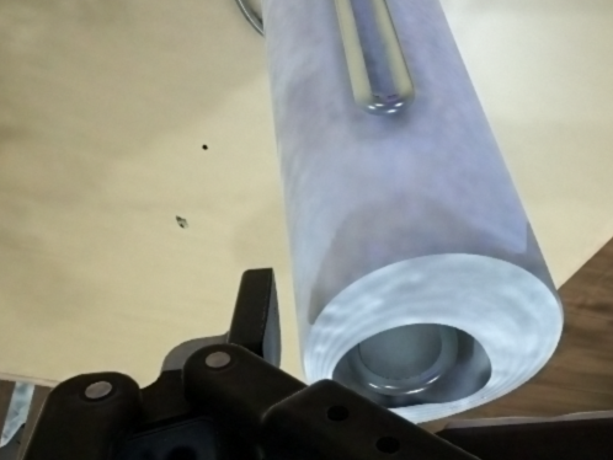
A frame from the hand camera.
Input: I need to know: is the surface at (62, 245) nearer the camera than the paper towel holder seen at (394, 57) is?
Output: no
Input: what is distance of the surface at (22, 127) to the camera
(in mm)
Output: 464 millimeters
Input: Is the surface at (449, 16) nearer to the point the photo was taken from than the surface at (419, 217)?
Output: no
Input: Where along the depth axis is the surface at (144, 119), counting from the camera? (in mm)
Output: 464 millimeters
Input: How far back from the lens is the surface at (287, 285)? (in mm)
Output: 596 millimeters
